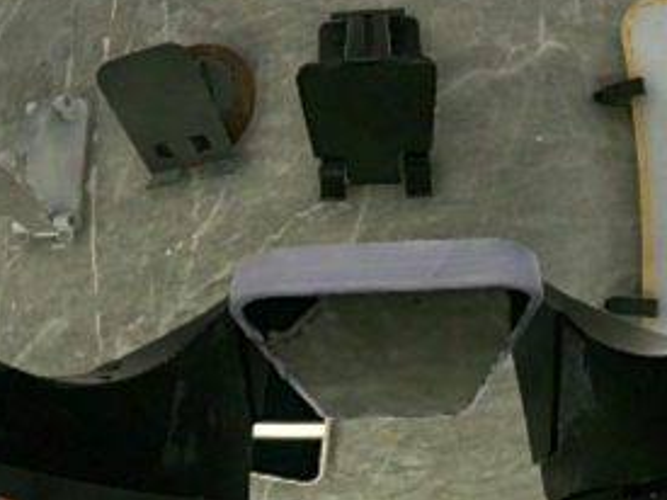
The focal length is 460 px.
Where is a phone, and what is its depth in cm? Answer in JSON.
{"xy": [328, 299], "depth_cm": 10.2}
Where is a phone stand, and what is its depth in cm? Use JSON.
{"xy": [154, 86], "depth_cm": 23.0}
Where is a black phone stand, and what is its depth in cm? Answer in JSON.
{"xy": [357, 120], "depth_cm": 23.5}
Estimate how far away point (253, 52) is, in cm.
29.5
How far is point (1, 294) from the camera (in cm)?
30.1
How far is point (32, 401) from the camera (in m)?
0.045
